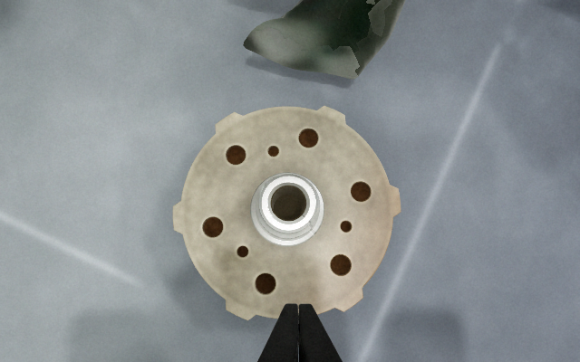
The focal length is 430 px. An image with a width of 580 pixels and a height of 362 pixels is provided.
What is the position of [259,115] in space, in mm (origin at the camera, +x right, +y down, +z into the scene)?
(-14, -31, 203)

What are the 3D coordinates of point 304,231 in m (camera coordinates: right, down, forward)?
(0.006, 0.021, 0.176)

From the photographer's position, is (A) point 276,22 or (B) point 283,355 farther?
(A) point 276,22

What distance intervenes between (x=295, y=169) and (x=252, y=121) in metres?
0.031

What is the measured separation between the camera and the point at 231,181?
7.83 inches

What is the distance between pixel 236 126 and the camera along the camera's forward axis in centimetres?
20.3

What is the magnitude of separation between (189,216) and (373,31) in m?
0.121

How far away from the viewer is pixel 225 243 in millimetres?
195

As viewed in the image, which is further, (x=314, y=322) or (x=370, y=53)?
(x=370, y=53)

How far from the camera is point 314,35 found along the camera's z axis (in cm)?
20.3

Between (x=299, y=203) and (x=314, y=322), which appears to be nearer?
(x=314, y=322)

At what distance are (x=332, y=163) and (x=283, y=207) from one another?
0.031 meters

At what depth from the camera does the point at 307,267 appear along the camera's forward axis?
0.194 metres

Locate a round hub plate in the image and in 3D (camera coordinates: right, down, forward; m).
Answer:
[285,170], at (-0.002, -0.005, 0.200)

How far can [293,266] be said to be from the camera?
194 mm

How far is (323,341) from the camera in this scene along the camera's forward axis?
0.389ft

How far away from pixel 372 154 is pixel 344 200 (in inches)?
1.01

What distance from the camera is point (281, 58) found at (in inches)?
8.34
